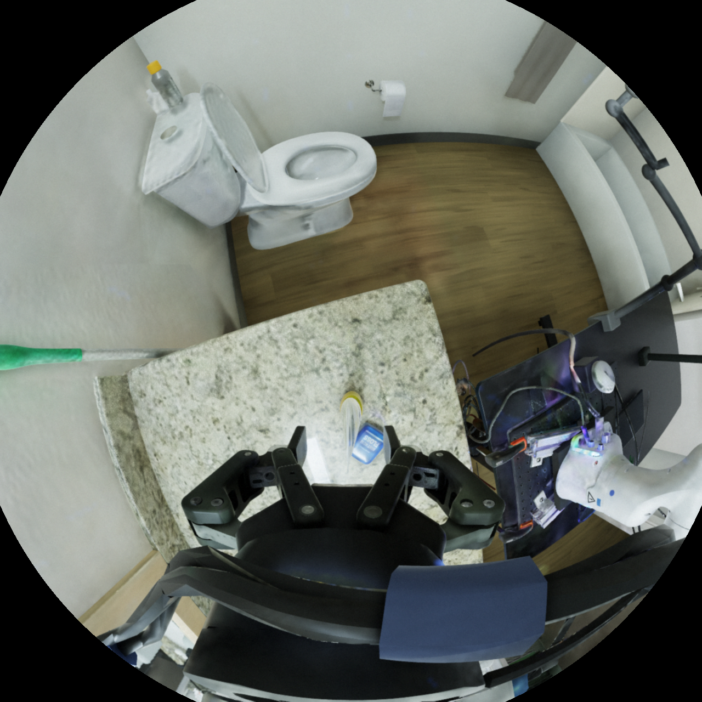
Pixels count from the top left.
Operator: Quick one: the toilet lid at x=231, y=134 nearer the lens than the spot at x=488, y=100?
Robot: Yes.
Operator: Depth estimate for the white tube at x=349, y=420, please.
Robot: Approximately 22.1 centimetres.
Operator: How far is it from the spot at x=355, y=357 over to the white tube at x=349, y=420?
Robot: Approximately 16.1 centimetres.
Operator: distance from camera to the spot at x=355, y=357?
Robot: Approximately 37.4 centimetres.
